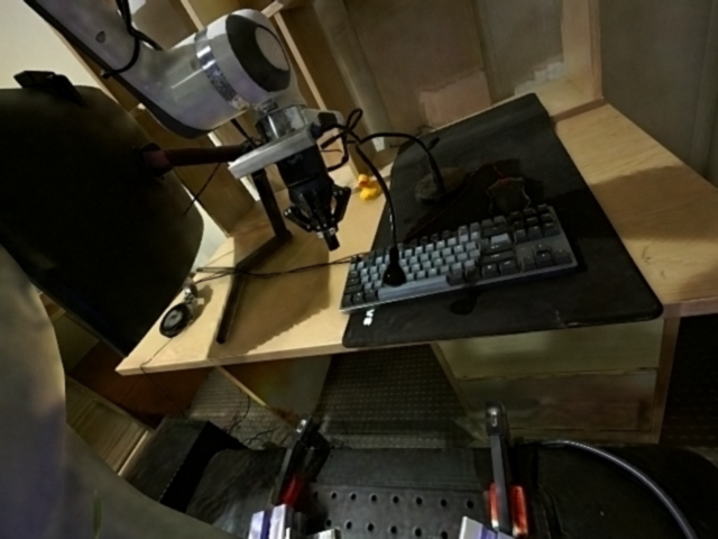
### depth from camera for the mouse at (506, 197)
Seen from the camera, the mouse at (506, 197) lies at a depth of 557 mm.

### From point (51, 267), how far is the rubber duck at (369, 186)?
The actual distance between point (51, 267) and the rubber duck at (369, 186) is close to 680 mm.

### Which is nearer to the camera, would you say: the rubber duck at (369, 186) or point (239, 518)?
Between point (239, 518) and the rubber duck at (369, 186), the nearer to the camera turns out to be point (239, 518).

### More than 400 mm between the camera and point (707, 102)? Yes or no?
Yes

### Compute the depth of point (494, 331) in camera coordinates.
The estimated depth of point (494, 331) from the camera is 406 mm.

### Distance from the mouse at (506, 197) to point (494, 331)?
A straight line from point (494, 331) to the mouse at (506, 197) would be 269 mm long.

### What depth would a depth sensor at the camera report for point (292, 215)?
Point (292, 215) is at a depth of 546 mm.

